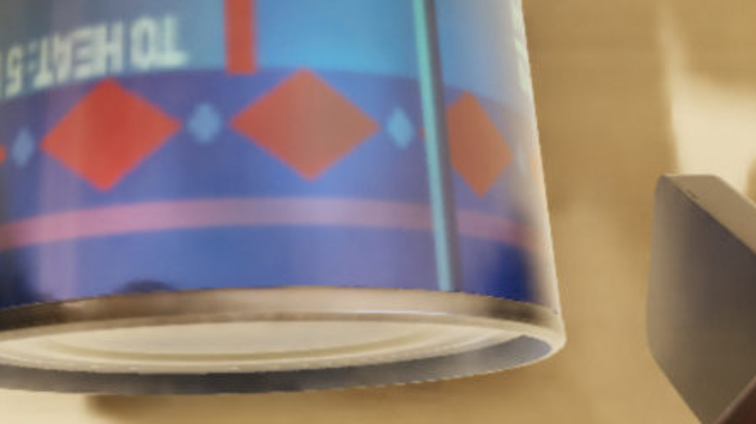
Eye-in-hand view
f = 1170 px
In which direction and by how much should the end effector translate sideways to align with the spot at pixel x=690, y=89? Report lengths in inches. 2.7 inches right, more or less.
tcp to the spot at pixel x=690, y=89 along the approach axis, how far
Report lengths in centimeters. I'd say 4.2 centimeters.
